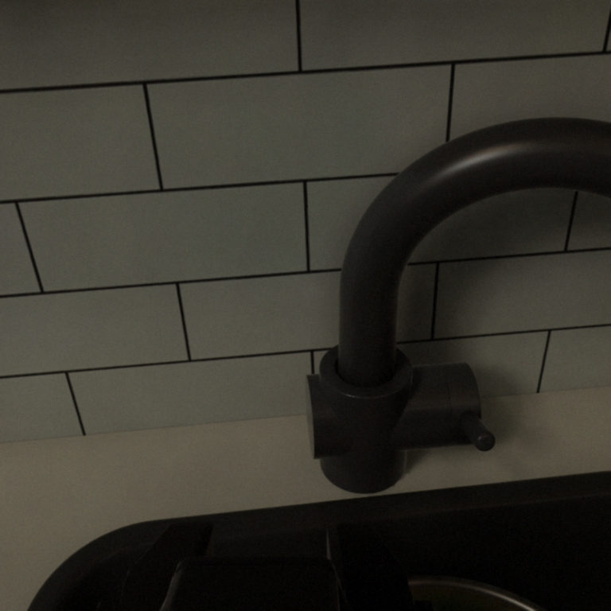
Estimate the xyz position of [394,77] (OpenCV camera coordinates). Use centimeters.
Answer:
(2.8, -7.3, 22.9)

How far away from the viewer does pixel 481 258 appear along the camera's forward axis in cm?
27.1

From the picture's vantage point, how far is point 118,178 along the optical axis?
24.0 centimetres

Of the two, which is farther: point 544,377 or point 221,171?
point 544,377

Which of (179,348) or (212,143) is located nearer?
(212,143)

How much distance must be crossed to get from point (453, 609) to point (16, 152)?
0.214m

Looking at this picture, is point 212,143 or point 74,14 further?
point 212,143

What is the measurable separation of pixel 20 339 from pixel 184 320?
6.3 centimetres

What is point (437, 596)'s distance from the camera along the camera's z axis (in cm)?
24.8

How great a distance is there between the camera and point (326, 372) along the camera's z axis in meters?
0.254

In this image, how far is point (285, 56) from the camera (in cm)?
22.3

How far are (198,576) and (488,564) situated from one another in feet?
0.593

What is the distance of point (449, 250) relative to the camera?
267mm

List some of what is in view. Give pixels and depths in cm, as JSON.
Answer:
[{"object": "faucet", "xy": [467, 179], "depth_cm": 19.8}]

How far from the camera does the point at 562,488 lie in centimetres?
26.3

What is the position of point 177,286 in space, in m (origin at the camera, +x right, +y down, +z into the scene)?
(-0.048, -0.007, 0.266)

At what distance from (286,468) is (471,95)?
0.155 m

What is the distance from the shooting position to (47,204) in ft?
0.798
